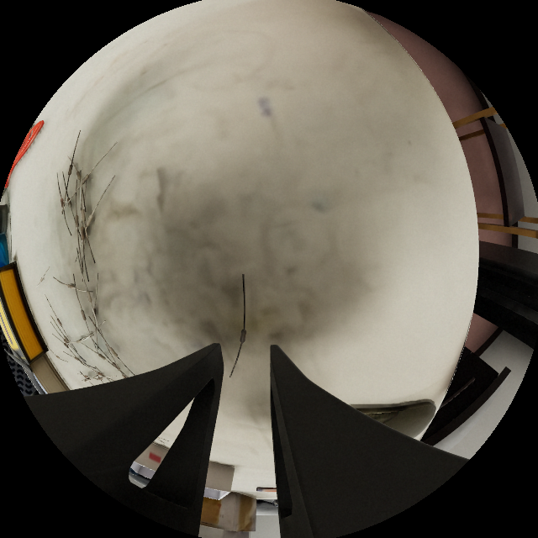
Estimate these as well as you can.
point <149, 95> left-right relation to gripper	left
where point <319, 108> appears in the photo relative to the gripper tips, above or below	above
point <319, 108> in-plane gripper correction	right by 3.1 centimetres, then up by 10.5 centimetres
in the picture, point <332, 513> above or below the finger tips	below
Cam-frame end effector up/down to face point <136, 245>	up
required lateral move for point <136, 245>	left
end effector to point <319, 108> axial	1.3 centimetres
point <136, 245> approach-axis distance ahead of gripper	1.2 centimetres
